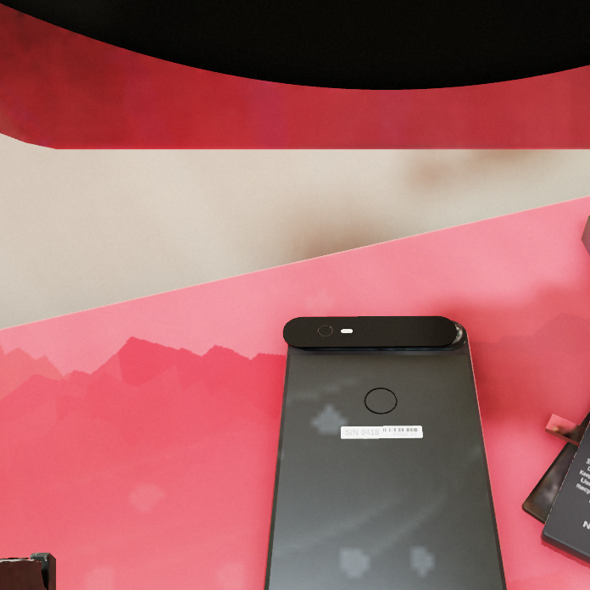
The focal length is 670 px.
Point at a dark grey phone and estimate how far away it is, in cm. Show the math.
Position in the image: (394, 561)
Opposite edges: (273, 485), (491, 485)
Apparent size = 491 - 273 = 218 px
Physical size ≈ 7.6 cm
Depth = focal length × physical size / apparent size = 670 × 7.6 / 218 = 23.4 cm
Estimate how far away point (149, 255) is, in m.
0.31
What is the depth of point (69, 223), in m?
0.29
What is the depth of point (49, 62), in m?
0.02
